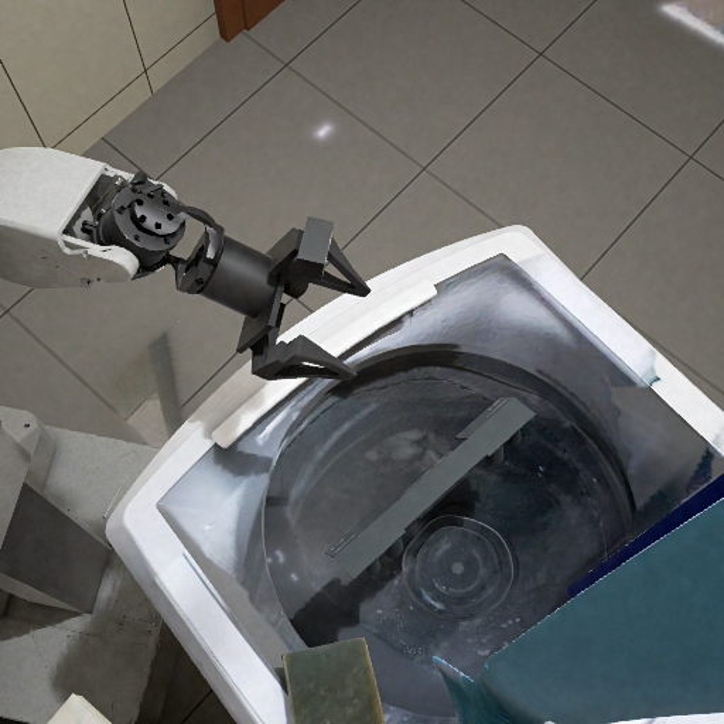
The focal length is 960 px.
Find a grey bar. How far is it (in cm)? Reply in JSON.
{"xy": [369, 533], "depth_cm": 91.8}
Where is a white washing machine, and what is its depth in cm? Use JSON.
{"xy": [170, 587], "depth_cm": 94.0}
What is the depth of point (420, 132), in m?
2.305
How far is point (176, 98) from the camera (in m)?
2.335
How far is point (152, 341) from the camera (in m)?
2.098
